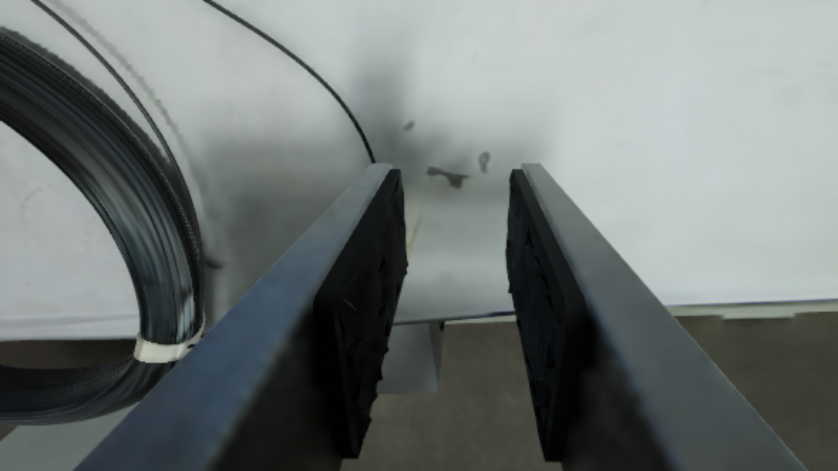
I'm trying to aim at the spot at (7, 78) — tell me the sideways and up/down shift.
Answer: 8.2 inches left, 0.8 inches up
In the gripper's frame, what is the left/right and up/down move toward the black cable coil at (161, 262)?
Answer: 6.5 inches left, 3.0 inches down
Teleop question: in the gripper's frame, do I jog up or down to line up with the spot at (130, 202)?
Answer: Down
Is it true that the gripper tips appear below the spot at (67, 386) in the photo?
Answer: No
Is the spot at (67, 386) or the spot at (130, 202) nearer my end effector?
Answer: The spot at (130, 202)
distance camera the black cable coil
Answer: 8.2 inches
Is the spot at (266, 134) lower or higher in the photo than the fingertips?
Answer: Higher
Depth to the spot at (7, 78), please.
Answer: 6.8 inches
